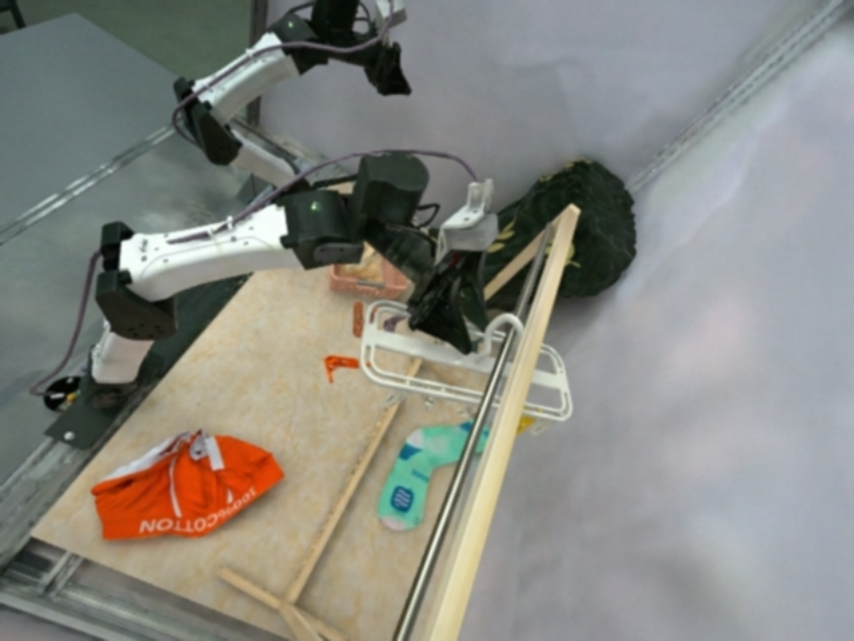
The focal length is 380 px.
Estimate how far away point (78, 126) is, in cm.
99.2
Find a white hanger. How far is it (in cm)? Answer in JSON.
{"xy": [455, 359], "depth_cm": 51.6}
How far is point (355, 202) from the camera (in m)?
0.429
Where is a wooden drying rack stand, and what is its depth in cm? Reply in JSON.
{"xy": [453, 578], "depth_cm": 26.3}
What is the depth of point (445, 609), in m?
0.253
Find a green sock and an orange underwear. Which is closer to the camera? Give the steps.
Green sock: pixel (396, 510), depth ≈ 83.8 cm
Orange underwear: pixel (162, 488), depth ≈ 67.4 cm
Depths: 67.4 < 83.8
Answer: orange underwear
